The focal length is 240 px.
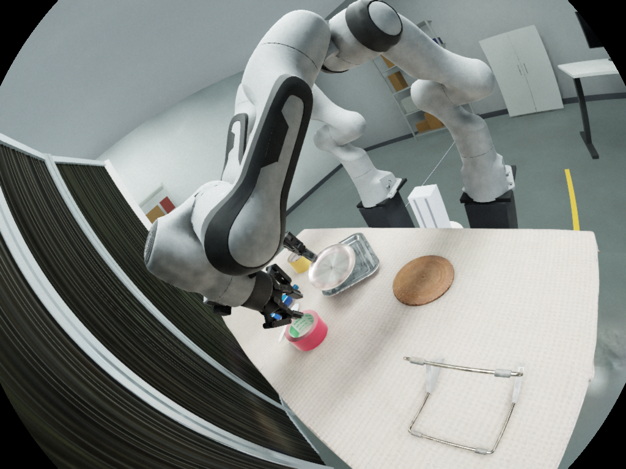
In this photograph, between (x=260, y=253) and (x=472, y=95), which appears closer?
(x=260, y=253)

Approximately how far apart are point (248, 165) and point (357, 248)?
0.614 metres

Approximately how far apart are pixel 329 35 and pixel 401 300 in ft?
1.794

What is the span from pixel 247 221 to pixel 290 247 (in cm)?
42.3

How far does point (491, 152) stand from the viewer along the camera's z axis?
1.628 feet

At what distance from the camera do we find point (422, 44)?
13.55 inches

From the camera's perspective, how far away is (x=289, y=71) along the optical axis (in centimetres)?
25.6

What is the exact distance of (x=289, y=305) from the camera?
2.411 ft

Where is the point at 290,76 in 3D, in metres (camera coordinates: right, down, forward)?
(-0.028, -0.191, 0.244)

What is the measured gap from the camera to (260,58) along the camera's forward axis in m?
0.261

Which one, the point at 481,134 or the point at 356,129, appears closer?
the point at 481,134

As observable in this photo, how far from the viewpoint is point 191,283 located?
29.9cm

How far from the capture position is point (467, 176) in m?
0.587

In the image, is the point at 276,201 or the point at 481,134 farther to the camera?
the point at 481,134

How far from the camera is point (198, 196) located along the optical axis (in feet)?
0.984

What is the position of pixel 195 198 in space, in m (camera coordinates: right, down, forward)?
(-0.163, -0.050, 0.303)

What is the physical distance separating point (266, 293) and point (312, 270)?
25.7cm
